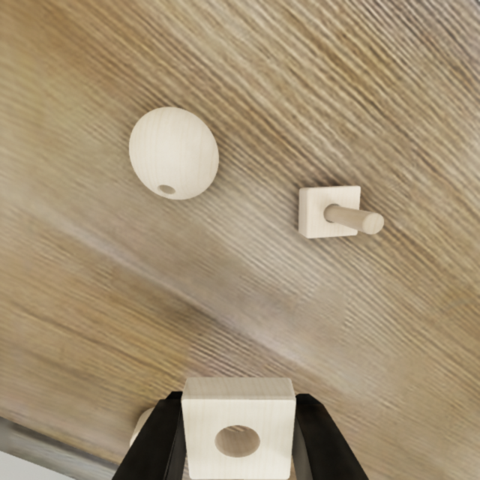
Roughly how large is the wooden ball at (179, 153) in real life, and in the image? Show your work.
True size: about 3.8 cm
Edges: (129, 153), (218, 153)
Apparent size = 218 - 129 = 89 px
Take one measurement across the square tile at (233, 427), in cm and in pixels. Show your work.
True size: about 4.2 cm
Edges: (183, 427), (293, 427)
Apparent size = 293 - 183 = 110 px
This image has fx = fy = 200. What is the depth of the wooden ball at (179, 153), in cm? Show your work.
Distance = focal length * true size / apparent size = 200 * 3.8 / 89 = 8.5 cm
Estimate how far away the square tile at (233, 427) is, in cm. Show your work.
Distance = focal length * true size / apparent size = 200 * 4.2 / 110 = 7.6 cm
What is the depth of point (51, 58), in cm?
10.5
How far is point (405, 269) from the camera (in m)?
0.142
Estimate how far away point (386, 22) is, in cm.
10.6
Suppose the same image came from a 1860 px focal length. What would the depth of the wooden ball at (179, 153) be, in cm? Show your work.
Distance = focal length * true size / apparent size = 1860 * 3.8 / 89 = 79.4 cm
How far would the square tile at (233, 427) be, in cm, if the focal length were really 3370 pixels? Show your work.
Distance = focal length * true size / apparent size = 3370 * 4.2 / 110 = 128.7 cm
